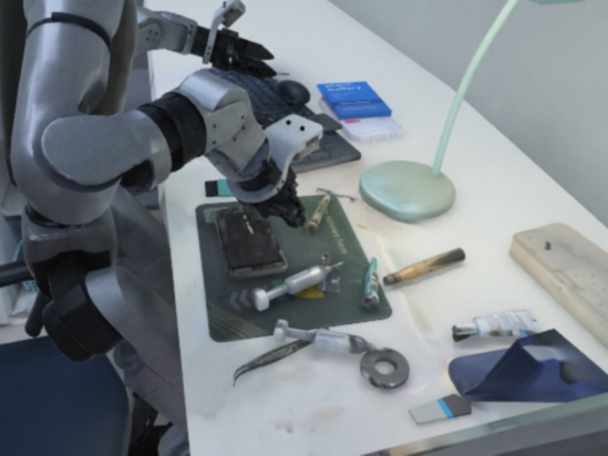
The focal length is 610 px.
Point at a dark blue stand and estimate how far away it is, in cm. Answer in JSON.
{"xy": [522, 376], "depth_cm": 57.3}
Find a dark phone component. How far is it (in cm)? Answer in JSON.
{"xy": [235, 249], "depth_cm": 76.5}
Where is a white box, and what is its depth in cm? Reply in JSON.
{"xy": [369, 126], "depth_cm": 106.1}
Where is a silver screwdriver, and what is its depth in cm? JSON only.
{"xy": [310, 280], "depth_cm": 70.4}
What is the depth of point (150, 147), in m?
0.455
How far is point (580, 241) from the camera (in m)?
0.765
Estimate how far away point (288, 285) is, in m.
0.694
